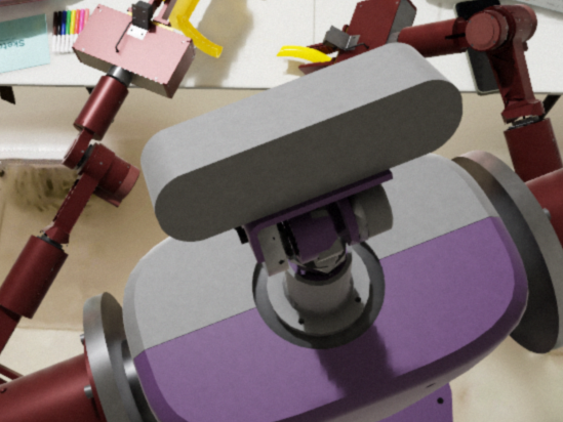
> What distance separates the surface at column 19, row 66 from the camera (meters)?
Maybe 1.163 m.
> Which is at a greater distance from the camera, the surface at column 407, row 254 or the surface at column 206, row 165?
The surface at column 407, row 254 is further away.
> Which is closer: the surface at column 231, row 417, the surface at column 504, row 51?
The nearer one is the surface at column 231, row 417.
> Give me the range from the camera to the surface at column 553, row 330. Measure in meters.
The surface at column 553, row 330 sits about 0.545 m away.
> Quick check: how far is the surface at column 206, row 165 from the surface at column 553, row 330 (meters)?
Somewhere around 0.350 m.
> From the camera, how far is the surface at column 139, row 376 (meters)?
The surface at column 139, row 376 sits about 0.476 m away.
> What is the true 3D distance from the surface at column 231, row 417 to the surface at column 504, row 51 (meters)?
My estimate is 0.685 m.
